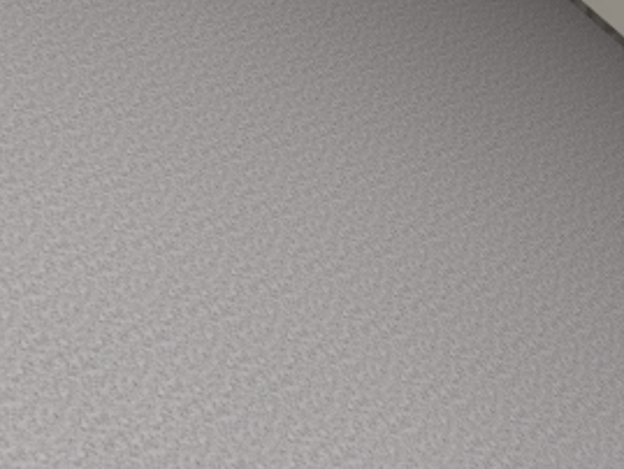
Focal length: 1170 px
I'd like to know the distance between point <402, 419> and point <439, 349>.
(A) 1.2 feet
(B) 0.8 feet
B
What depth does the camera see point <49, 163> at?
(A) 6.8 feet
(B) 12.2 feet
A
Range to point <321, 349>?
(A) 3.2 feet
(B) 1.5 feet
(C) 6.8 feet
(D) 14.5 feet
C
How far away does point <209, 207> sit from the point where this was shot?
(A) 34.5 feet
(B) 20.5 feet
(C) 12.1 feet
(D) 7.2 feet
D
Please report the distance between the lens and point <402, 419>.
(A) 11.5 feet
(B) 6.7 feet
B
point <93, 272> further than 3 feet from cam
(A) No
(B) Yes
B
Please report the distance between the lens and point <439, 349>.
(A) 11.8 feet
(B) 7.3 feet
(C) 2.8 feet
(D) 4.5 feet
B
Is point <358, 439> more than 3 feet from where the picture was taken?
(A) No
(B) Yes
B
